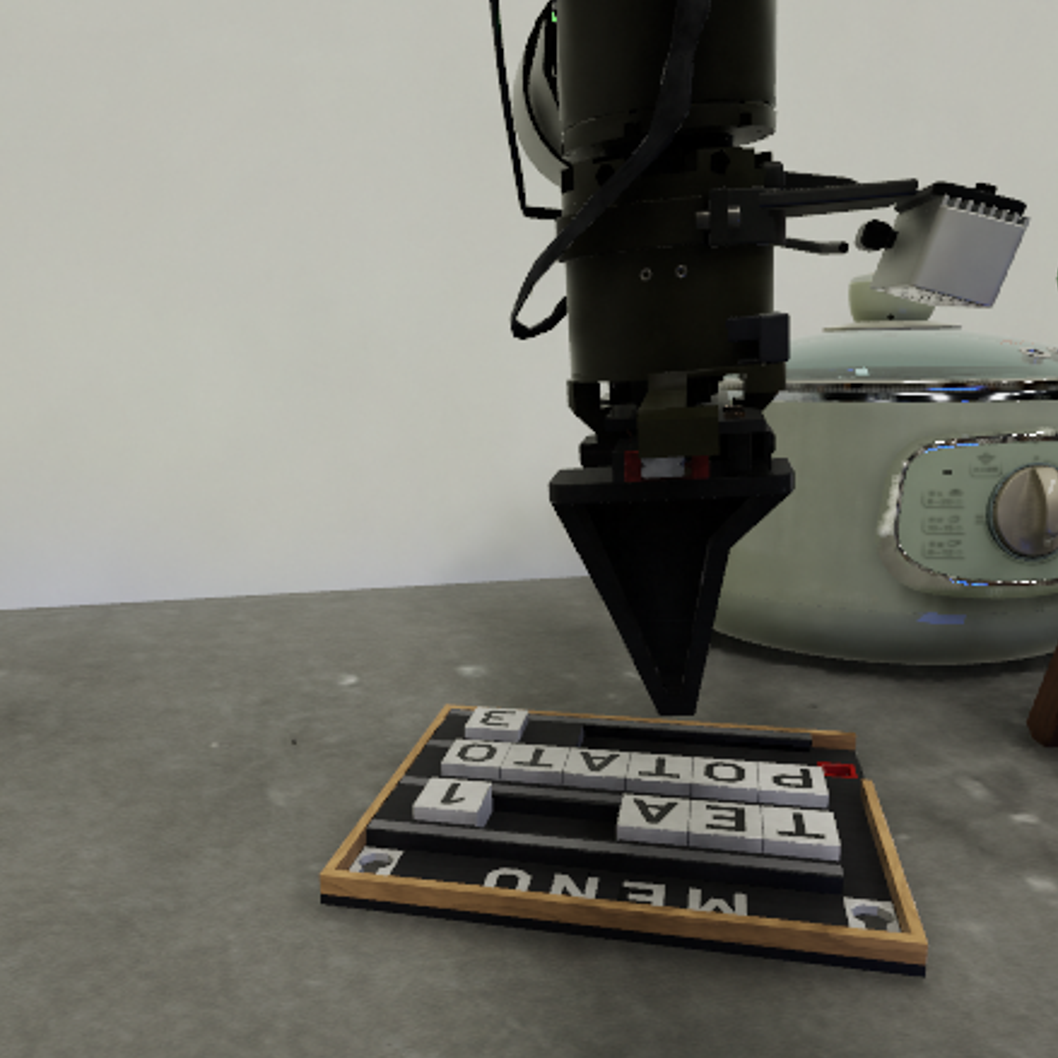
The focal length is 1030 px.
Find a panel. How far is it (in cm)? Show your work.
Location: (666, 815)
Edge pixels: (378, 793), (898, 856)
Size in the image = sqrt((898 - 378)^2 + (856 - 793)^2) = 524 px
Actual size ≈ 16.6 cm
Distance = focal length * actual size / size in the image = 1030 * 16.6 / 524 = 32.6 cm
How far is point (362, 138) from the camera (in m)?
0.65
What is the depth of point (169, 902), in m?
0.31
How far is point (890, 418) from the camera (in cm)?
46.4
